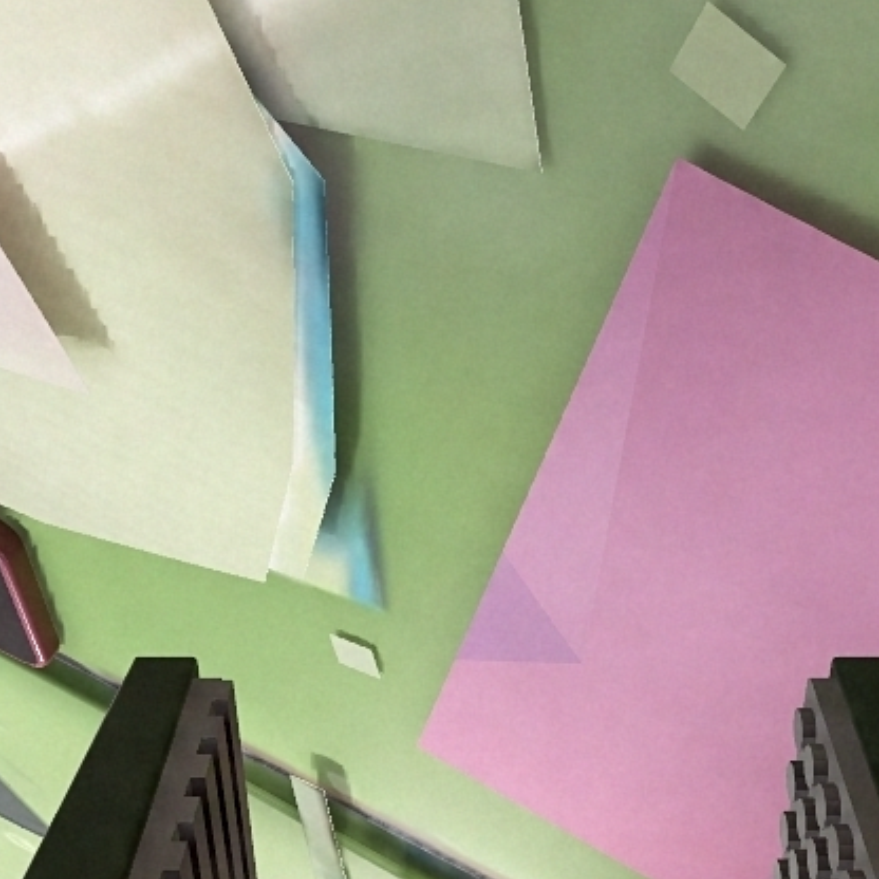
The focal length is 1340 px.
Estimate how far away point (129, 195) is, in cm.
22.2
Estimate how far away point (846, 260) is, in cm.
17.5
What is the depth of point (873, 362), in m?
0.185
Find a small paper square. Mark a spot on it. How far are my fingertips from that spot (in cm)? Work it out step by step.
Where the fingertips would meet: pixel (514, 785), depth ≈ 10.7 cm
Small paper square: pixel (721, 79), depth ≈ 16.6 cm
Ahead = object depth − fingertip depth = 16.6 − 10.7 = 5.9 cm
Right of the fingertips ≈ 2.6 cm
Down from the fingertips ≈ -7.3 cm
Total distance = √(ahead² + right² + down²) = √(5.9² + 2.6² + (-7.3)²) = 9.7 cm
